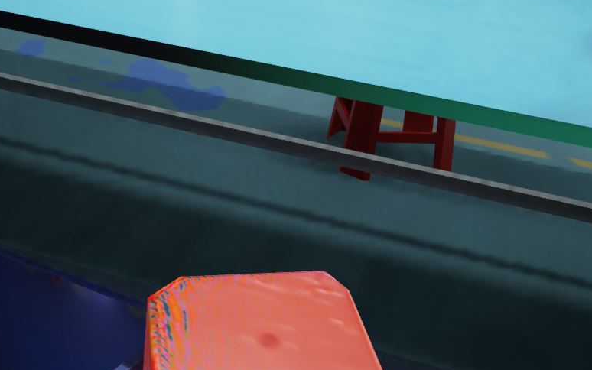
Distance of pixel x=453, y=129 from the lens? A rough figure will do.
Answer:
roughly 2.54 meters
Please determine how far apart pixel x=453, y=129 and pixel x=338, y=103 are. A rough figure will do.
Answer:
roughly 0.36 meters
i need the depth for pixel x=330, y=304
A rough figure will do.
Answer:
roughly 1.10 meters
